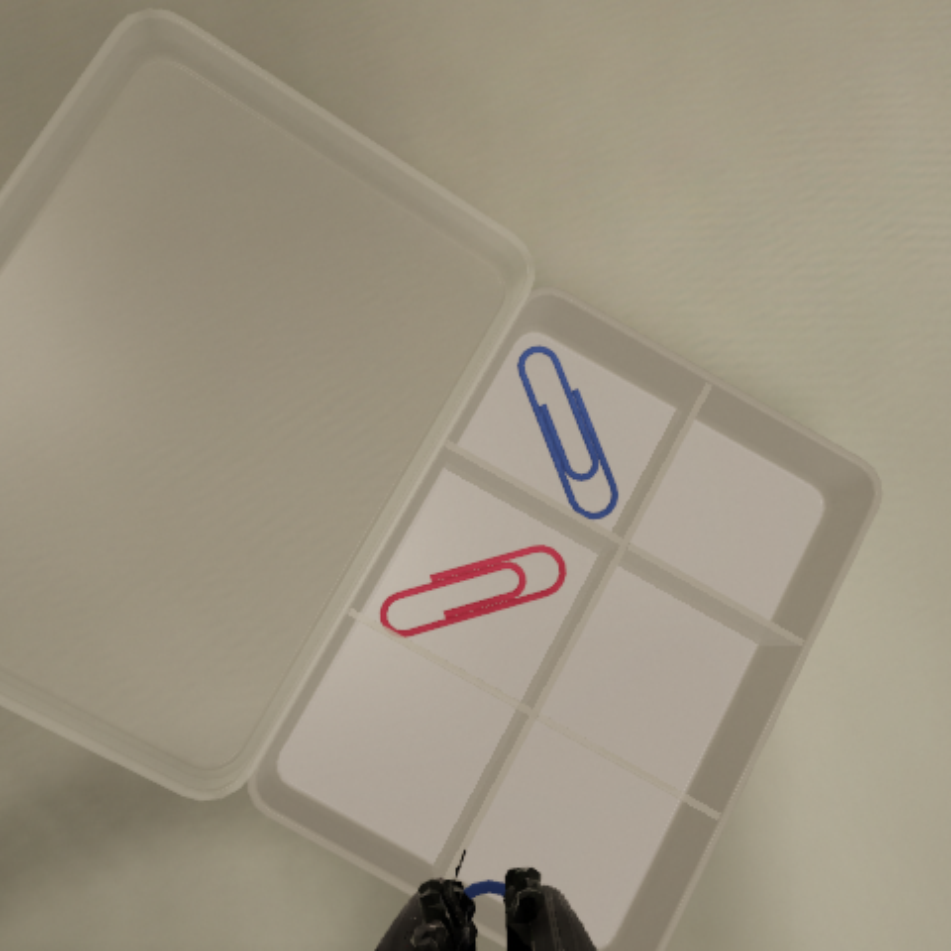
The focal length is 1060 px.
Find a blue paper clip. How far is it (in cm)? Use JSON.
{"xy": [595, 448], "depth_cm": 15.9}
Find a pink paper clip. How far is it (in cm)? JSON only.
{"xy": [494, 567], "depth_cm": 15.5}
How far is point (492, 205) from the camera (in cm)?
16.7
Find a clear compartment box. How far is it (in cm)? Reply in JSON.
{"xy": [88, 557], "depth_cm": 13.6}
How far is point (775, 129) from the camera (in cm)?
17.5
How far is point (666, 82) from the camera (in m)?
0.174
